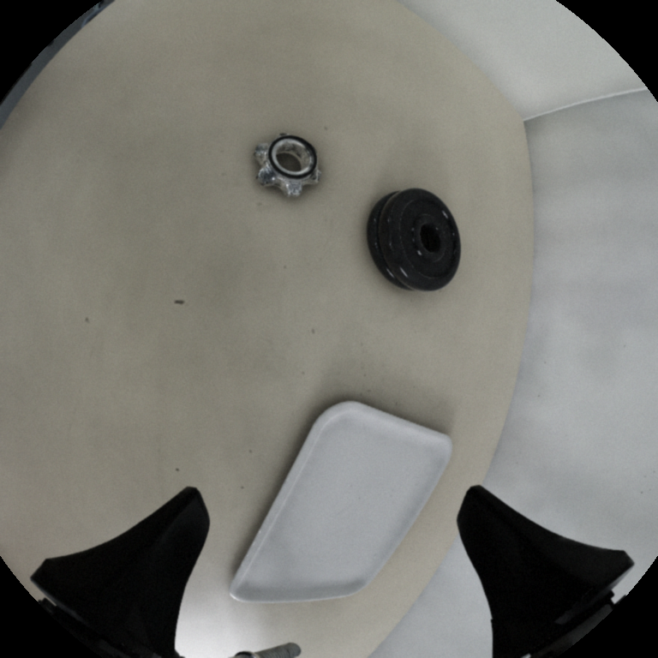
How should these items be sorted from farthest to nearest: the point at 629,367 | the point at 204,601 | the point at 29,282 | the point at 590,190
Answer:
1. the point at 590,190
2. the point at 629,367
3. the point at 204,601
4. the point at 29,282

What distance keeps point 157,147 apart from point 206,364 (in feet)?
0.54

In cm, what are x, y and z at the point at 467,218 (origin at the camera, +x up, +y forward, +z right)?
(13.2, 28.3, 16.5)

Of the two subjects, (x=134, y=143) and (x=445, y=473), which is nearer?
(x=134, y=143)

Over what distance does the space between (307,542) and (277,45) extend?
19.46 inches

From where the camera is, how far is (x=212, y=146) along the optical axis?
0.16 meters

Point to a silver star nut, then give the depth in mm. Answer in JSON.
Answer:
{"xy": [307, 158], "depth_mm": 179}

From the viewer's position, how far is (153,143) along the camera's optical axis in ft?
0.45

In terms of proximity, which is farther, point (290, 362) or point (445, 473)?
point (445, 473)

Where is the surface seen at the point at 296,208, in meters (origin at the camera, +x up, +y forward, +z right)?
(0.091, 0.193, -0.024)

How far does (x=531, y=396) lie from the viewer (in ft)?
1.12

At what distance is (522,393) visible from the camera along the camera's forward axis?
0.36 meters

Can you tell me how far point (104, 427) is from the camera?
141 mm

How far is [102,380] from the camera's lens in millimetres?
141

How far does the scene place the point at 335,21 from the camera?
0.18 m

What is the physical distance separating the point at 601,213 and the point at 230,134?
524 mm

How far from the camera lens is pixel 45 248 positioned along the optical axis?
0.11 m

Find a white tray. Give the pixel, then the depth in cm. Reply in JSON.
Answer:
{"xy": [376, 502], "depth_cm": 25.1}

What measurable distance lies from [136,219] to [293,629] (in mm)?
531

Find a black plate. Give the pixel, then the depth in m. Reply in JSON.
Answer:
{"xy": [416, 202], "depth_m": 0.209}
